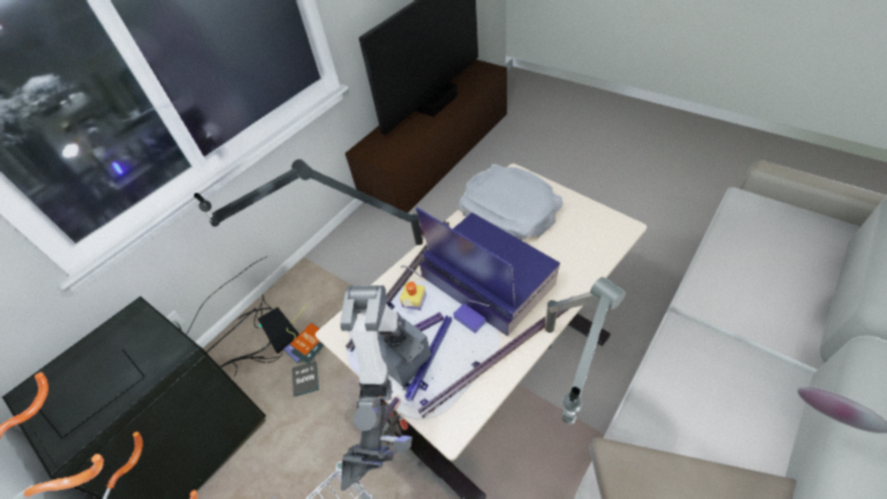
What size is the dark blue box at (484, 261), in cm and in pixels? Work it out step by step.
Actual size ≈ 46.8 cm
Endpoints: (420, 225), (538, 292)
Size in pixels = √((538 - 420)² + (292 - 225)²) = 136 px
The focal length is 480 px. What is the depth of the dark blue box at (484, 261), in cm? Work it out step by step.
Distance = focal length × actual size / size in pixels = 480 × 46.8 / 136 = 165.2 cm
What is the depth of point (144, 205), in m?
2.216
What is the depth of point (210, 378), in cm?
204.2
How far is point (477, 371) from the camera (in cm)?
157.1
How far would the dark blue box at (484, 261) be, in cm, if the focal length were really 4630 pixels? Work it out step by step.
Distance = focal length × actual size / size in pixels = 4630 × 46.8 / 136 = 1593.3 cm
